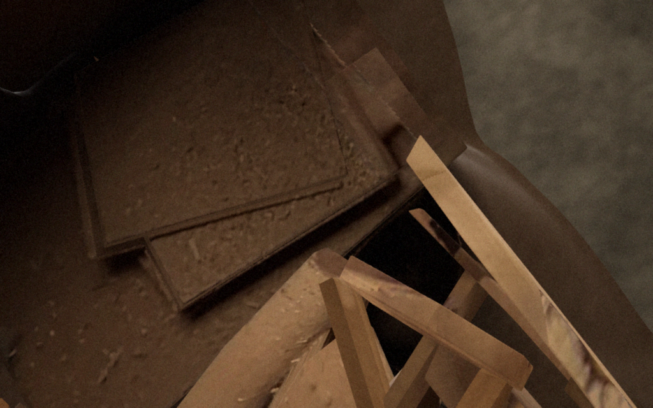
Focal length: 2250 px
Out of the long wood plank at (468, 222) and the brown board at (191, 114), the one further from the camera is the brown board.
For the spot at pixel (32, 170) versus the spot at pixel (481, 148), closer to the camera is the spot at pixel (32, 170).
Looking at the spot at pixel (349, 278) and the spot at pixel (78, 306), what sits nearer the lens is the spot at pixel (349, 278).
